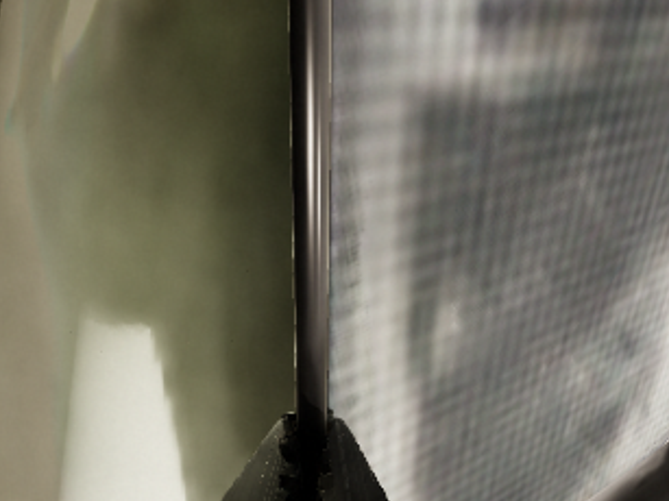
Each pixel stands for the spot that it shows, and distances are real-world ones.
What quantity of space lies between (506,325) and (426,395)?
0.089ft

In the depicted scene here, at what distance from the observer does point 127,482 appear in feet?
0.49

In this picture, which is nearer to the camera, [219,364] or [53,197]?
[219,364]

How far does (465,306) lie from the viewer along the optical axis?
0.395 feet

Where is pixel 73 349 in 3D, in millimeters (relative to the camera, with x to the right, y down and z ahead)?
(-75, 29, 154)

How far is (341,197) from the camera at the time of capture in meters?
0.09

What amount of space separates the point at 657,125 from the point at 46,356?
0.20 m

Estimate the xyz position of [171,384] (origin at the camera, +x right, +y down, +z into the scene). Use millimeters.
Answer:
(-43, 35, 139)

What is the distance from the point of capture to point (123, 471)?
149 millimetres

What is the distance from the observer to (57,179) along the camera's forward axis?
171 millimetres

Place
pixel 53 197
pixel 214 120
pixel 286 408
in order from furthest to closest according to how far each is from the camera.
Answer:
pixel 53 197, pixel 286 408, pixel 214 120

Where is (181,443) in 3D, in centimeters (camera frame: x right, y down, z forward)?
(-4.2, 5.2, 14.5)

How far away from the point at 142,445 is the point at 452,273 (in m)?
0.10

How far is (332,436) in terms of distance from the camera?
0.277 ft

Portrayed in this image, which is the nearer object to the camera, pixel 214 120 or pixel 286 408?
pixel 214 120

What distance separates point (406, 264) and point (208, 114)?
0.06m

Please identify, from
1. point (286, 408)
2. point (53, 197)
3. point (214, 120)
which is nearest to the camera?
point (214, 120)

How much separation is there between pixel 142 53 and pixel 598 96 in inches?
3.95

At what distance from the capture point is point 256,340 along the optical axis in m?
0.14

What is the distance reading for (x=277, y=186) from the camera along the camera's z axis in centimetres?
12.7

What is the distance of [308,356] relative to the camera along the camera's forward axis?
76 millimetres

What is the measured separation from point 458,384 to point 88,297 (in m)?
0.10
